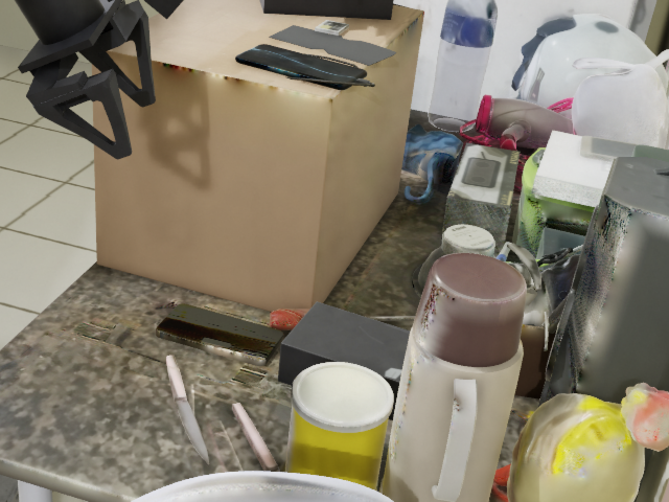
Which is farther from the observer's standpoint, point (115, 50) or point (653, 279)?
point (115, 50)

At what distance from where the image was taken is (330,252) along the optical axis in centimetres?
126.2

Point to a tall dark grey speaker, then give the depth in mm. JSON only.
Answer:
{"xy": [646, 325], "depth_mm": 888}

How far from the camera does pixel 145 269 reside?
1.297m

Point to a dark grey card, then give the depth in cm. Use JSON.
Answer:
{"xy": [365, 53], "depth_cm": 124.1}

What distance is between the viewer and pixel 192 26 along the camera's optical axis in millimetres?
1275

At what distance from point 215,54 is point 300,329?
1.147ft

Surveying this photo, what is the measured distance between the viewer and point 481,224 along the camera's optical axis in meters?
1.406

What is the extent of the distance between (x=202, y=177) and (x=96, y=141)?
42.0cm

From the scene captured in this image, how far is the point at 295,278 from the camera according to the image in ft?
4.023

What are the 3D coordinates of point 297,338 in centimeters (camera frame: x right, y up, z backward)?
(-4.3, -10.0, -112.3)

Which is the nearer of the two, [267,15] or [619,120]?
[267,15]

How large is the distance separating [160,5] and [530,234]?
825 mm

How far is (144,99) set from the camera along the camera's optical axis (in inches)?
34.13

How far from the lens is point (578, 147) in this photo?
147.6 centimetres

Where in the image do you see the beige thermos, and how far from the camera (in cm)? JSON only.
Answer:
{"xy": [457, 454], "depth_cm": 83.0}

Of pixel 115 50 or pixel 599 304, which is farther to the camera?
pixel 115 50

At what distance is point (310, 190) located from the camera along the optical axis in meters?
1.162

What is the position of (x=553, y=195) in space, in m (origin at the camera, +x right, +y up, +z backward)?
(0.308, 0.079, -1.377)

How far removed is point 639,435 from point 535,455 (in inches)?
4.12
